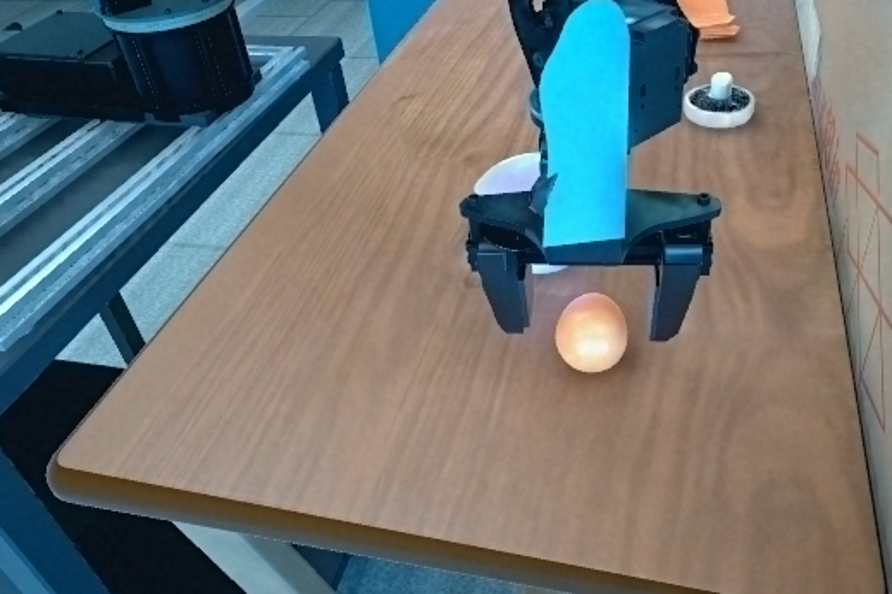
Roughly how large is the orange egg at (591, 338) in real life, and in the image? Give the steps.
Actual span ≈ 3.5 cm
Endpoints: (591, 293), (591, 371)
Apparent span = 371 − 293 = 78 px
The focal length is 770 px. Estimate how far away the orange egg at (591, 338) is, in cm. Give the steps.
Distance from the camera = focal length × actual span ÷ apparent span = 770 × 3.5 ÷ 78 = 34.6 cm
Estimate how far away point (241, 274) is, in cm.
41.7
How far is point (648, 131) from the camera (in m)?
0.24
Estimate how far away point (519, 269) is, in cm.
31.1
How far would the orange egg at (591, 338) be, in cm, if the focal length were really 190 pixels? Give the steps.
Distance from the camera = focal length × actual span ÷ apparent span = 190 × 3.5 ÷ 78 = 8.5 cm
